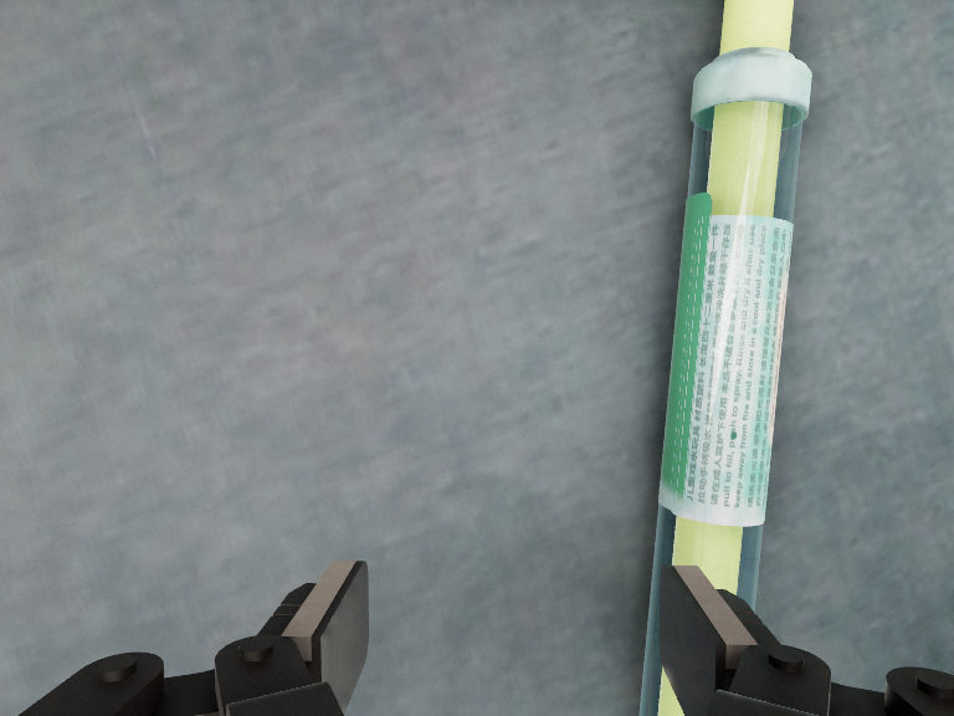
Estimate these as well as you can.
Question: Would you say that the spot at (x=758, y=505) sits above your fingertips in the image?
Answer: yes

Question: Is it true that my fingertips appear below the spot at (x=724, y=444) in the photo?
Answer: yes

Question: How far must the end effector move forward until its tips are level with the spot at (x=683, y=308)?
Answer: 0.050 m

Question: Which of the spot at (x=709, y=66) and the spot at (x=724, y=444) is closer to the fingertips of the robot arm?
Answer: the spot at (x=724, y=444)

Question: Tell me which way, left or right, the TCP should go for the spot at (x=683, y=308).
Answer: right

